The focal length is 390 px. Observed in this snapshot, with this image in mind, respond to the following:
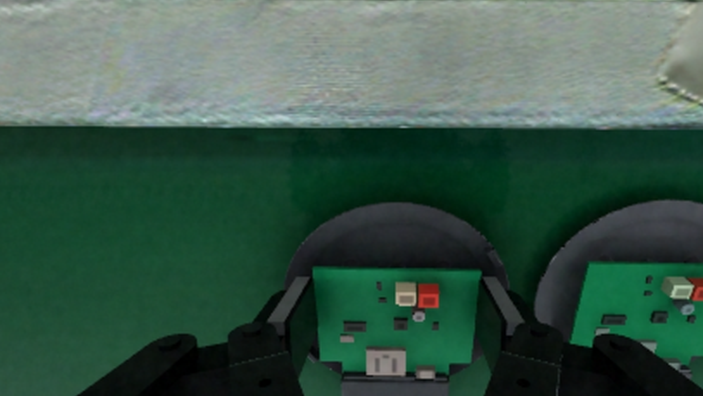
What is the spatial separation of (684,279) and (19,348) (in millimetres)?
290

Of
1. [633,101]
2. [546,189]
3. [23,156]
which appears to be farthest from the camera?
[23,156]

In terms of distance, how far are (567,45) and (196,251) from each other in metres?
0.16

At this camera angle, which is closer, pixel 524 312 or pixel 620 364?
pixel 620 364

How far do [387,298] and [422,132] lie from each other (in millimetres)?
62

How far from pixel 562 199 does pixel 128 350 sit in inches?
8.08

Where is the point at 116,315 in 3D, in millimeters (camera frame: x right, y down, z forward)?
(-102, 53, 191)

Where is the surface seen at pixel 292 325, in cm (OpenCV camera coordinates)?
(-1.6, 3.7, 11.7)

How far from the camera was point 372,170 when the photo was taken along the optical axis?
14.9 cm

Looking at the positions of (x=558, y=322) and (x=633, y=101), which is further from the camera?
(x=558, y=322)

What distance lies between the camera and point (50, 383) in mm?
212

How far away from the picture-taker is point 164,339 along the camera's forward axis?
10.3cm

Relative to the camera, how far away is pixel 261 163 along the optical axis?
6.04 inches

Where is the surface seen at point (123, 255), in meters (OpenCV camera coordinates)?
(-0.092, 0.024, 0.177)

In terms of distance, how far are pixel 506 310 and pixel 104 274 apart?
16.6 centimetres

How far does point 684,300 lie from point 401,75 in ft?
0.44

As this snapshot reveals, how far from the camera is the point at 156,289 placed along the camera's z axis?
0.18 m

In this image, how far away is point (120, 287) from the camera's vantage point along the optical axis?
0.18 metres

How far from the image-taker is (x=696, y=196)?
5.34 inches

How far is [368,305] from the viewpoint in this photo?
146 millimetres

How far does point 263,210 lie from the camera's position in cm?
16.1

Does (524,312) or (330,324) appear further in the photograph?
(330,324)

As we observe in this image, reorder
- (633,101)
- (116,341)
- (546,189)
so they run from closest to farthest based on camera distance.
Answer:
1. (633,101)
2. (546,189)
3. (116,341)
